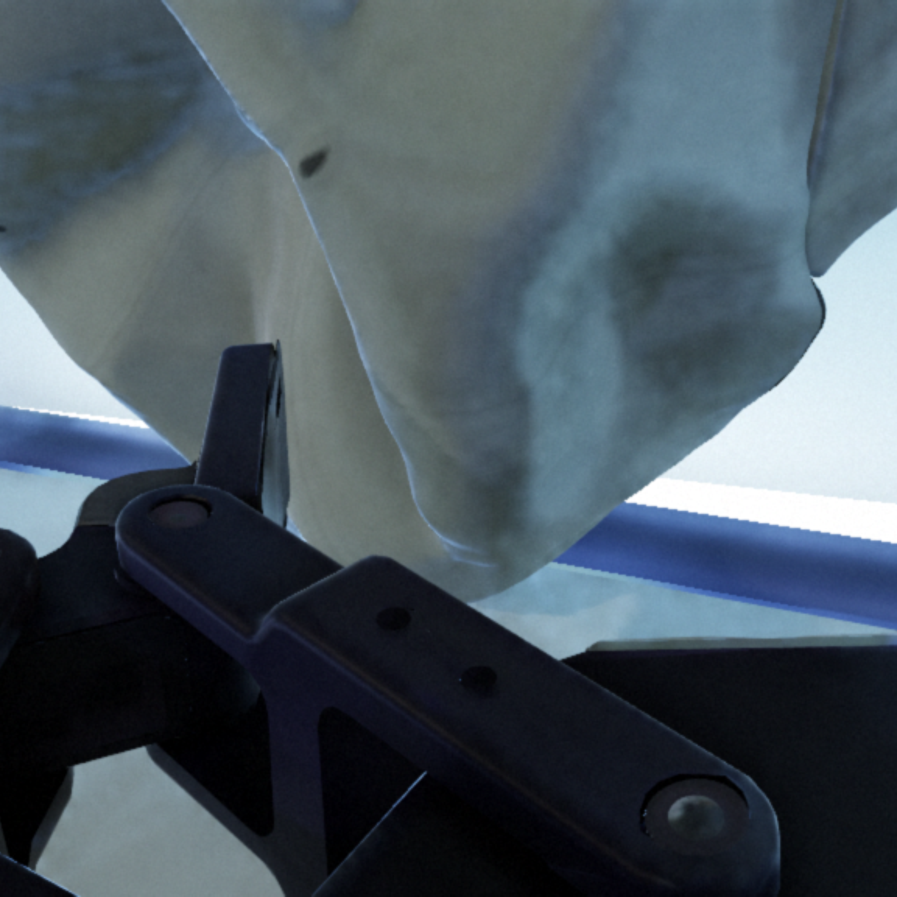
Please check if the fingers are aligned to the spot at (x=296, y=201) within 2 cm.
no
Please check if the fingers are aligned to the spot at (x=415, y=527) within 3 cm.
no
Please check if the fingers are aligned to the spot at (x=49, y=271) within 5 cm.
no
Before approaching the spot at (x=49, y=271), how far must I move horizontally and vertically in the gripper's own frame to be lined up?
left: 9.9 cm, then down: 2.2 cm
